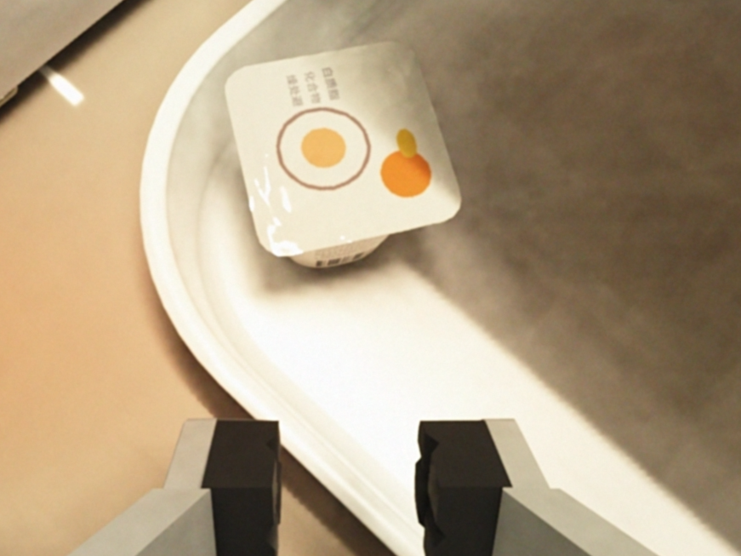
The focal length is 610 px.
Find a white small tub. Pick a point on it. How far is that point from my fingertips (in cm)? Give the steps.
Where the fingertips would meet: pixel (347, 446), depth ≈ 10.1 cm
White small tub: pixel (344, 143), depth ≈ 19.0 cm
Forward = object depth − fingertip depth = 19.0 − 10.1 = 8.9 cm
Right of the fingertips ≈ 0.4 cm
Down from the fingertips ≈ -6.9 cm
Distance = √(forward² + right² + down²) = √(8.9² + 0.4² + (-6.9)²) = 11.3 cm
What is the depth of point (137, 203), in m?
0.250
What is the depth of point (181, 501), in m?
0.077
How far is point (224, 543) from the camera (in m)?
0.084
